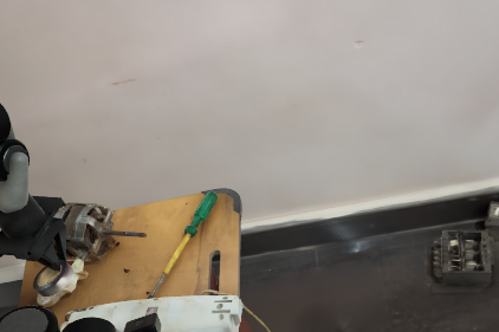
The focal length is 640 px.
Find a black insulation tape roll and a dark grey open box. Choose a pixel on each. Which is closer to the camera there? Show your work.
Black insulation tape roll: at (60, 281), depth ≈ 93.5 cm
Dark grey open box: at (475, 251), depth ≈ 160.6 cm
Comparison: 93.5 < 160.6
Closer to the camera: black insulation tape roll
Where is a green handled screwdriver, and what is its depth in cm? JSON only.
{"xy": [201, 217], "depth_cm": 114.1}
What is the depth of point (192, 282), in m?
1.048
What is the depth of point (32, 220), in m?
0.881
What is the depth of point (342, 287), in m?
1.634
